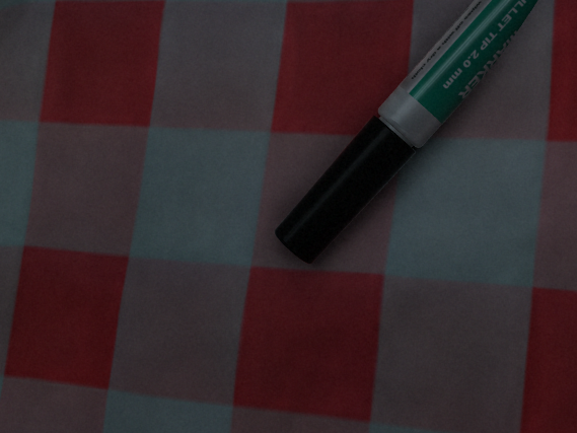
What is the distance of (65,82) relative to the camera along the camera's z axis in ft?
1.297

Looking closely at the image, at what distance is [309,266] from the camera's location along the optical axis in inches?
13.80

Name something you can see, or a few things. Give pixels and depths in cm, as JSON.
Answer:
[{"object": "marker", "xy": [406, 115], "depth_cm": 33.8}, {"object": "black cylinder", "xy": [345, 175], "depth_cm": 34.1}]

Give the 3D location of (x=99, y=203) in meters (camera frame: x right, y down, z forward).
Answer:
(-0.058, -0.004, 0.381)

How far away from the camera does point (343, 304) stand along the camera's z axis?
0.343m

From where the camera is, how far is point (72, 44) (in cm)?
39.6

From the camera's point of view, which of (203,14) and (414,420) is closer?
(414,420)

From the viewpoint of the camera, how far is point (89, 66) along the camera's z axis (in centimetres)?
39.2

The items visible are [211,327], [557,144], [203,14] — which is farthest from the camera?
[203,14]

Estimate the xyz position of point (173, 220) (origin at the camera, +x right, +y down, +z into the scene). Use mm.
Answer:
(-34, 1, 370)

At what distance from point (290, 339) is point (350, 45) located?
0.087 m

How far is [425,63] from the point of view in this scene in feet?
1.114

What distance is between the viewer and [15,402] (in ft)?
1.248

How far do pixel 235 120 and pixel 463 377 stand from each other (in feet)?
0.337

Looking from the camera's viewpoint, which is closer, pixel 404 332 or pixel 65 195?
pixel 404 332

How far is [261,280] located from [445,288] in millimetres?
54

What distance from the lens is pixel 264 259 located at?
35.7 cm

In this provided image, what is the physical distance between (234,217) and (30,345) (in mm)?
78
